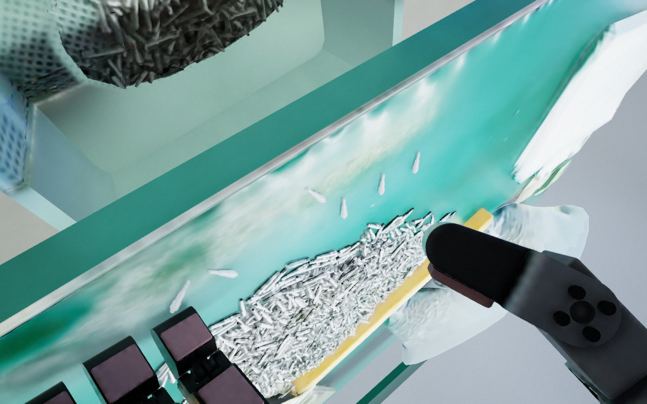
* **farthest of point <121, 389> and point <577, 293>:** point <121, 389>
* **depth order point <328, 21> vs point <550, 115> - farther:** point <550, 115>
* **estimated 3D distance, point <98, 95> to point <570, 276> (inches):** 11.8
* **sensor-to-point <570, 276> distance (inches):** 4.3
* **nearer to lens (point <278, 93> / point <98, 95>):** point <98, 95>
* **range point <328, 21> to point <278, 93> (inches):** 3.1
